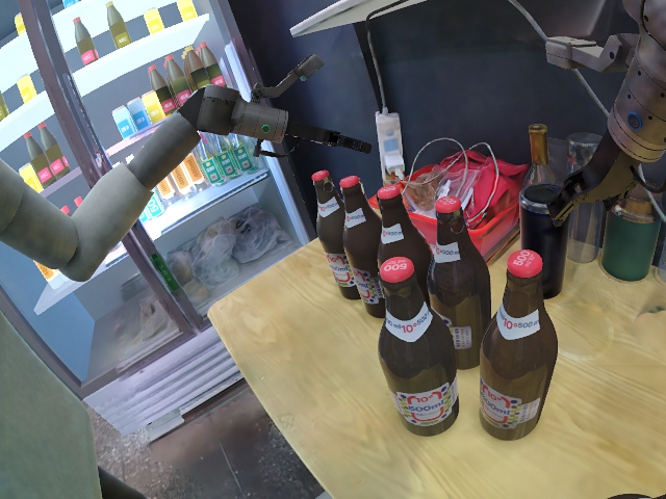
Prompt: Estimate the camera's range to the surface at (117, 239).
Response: ~448 millimetres

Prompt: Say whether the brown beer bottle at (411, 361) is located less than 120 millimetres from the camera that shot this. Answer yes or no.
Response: no

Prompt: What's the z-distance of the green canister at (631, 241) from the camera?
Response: ~380 millimetres

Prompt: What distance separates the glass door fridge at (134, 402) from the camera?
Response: ~1169 millimetres

